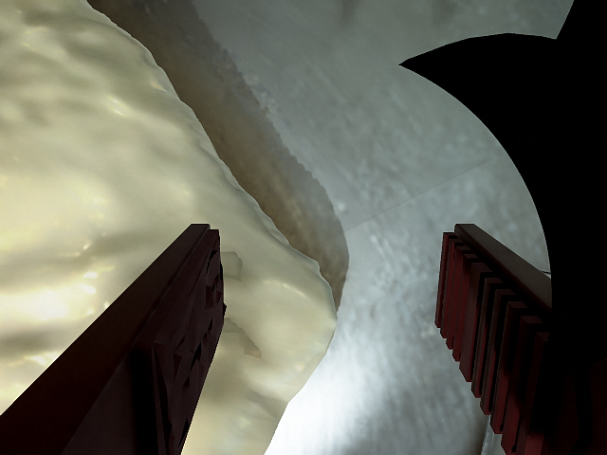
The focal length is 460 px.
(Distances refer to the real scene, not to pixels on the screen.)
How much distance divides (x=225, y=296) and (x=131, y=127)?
84 mm

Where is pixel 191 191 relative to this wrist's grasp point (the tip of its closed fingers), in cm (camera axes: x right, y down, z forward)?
(-5.6, -2.6, 11.3)

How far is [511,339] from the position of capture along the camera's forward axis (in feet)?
0.202

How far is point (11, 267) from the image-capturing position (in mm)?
188

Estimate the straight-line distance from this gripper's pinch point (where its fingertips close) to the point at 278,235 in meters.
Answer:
0.134

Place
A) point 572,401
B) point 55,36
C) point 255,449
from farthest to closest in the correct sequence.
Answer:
point 255,449
point 55,36
point 572,401

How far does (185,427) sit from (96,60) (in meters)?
0.190

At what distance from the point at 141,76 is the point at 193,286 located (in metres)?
0.177

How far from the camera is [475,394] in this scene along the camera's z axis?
74mm

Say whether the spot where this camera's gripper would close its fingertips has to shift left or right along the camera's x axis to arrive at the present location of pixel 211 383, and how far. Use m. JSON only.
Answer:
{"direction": "left", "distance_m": 0.041}

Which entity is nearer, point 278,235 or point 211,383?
point 211,383

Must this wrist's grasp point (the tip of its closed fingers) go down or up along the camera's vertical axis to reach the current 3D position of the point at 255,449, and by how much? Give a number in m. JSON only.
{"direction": "down", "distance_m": 0.098}

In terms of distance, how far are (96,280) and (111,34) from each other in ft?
0.375

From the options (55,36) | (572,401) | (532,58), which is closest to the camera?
(532,58)

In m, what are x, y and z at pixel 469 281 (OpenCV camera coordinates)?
(0.027, 0.009, 0.076)

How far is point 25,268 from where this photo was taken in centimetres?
18.8

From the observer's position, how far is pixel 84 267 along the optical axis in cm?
18.8

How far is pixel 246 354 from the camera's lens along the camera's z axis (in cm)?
19.7

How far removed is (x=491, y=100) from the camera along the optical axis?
17 millimetres

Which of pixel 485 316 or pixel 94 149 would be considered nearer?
pixel 485 316

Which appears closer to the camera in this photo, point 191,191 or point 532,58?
point 532,58

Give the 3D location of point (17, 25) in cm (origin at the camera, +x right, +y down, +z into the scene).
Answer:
(-12.4, -8.8, 20.2)

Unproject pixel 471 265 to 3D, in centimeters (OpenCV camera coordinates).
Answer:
(2.7, 0.6, 7.5)

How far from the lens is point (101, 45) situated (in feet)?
0.691

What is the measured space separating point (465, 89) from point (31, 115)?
207 millimetres

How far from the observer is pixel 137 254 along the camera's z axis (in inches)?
7.48
